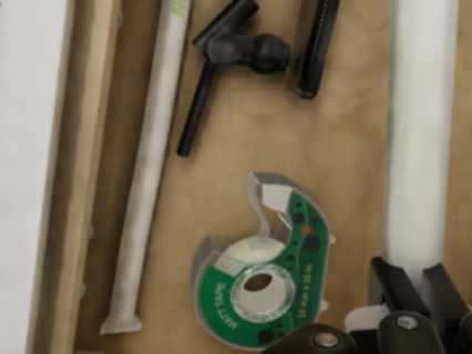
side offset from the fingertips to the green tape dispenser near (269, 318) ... 43 mm to the left.
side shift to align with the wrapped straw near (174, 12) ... 87 mm to the left.
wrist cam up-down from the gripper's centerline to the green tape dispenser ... 80 mm down.
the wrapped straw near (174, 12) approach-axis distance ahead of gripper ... 126 mm.
